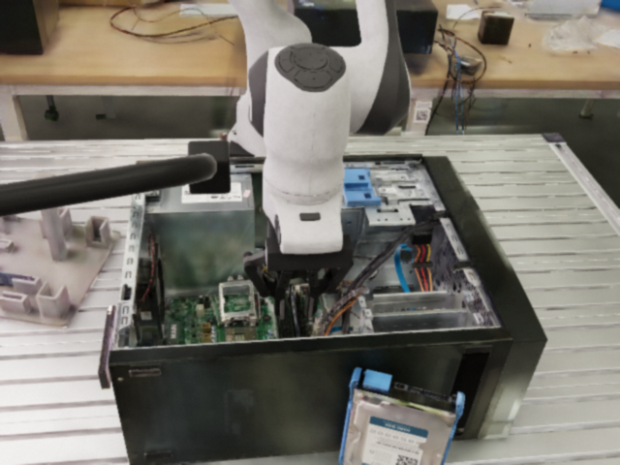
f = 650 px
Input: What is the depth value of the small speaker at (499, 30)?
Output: 1.78m
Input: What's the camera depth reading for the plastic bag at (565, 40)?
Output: 1.81m
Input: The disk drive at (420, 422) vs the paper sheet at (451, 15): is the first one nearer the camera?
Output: Yep
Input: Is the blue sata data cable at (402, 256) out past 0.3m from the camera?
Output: Yep
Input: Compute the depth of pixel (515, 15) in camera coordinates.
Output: 1.99m
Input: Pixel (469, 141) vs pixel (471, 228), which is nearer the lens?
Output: Pixel (471, 228)
